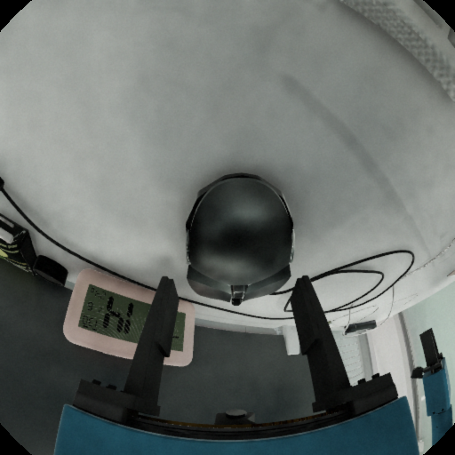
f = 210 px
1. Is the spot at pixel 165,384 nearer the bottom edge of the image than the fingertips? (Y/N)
Y
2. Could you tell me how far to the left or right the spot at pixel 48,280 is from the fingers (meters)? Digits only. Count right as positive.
-0.216
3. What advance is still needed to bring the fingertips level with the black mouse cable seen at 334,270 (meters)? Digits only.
0.041
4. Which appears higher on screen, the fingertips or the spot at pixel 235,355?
the fingertips
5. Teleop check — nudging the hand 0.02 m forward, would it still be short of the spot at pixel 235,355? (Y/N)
Y
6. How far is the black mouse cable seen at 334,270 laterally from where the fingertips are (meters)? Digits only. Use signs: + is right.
0.095
